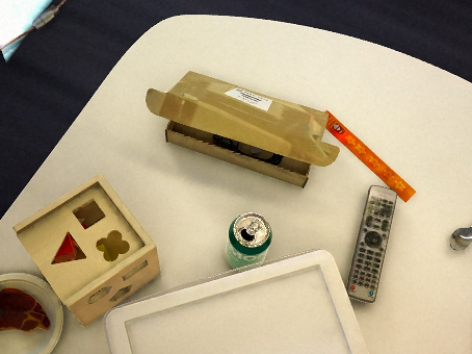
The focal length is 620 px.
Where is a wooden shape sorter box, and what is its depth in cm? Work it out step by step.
Position in the image: (131, 255)
Endpoints: (45, 278), (134, 216)
Size in the image = √((134 − 45)² + (278 − 216)²) = 108 px
Physical size ≈ 14.5 cm
Depth = focal length × physical size / size in the image = 620 × 14.5 / 108 = 83.2 cm
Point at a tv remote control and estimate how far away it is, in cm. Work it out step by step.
Position in the image: (378, 220)
Endpoints: (356, 240), (386, 247)
Size in the image = √((386 − 356)² + (247 − 240)²) = 31 px
Physical size ≈ 5.1 cm
Depth = focal length × physical size / size in the image = 620 × 5.1 / 31 = 102.0 cm
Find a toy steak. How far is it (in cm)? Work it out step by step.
Position in the image: (27, 309)
Endpoints: (25, 292), (25, 332)
Size in the image = 332 − 292 = 40 px
Physical size ≈ 5.9 cm
Depth = focal length × physical size / size in the image = 620 × 5.9 / 40 = 91.5 cm
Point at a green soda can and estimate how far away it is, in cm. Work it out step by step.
Position in the image: (253, 230)
Endpoints: (227, 237), (270, 245)
Size in the image = √((270 − 227)² + (245 − 237)²) = 44 px
Physical size ≈ 6.4 cm
Depth = focal length × physical size / size in the image = 620 × 6.4 / 44 = 90.2 cm
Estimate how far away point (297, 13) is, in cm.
216.8
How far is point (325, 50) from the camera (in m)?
1.200
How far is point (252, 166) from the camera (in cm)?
106.8
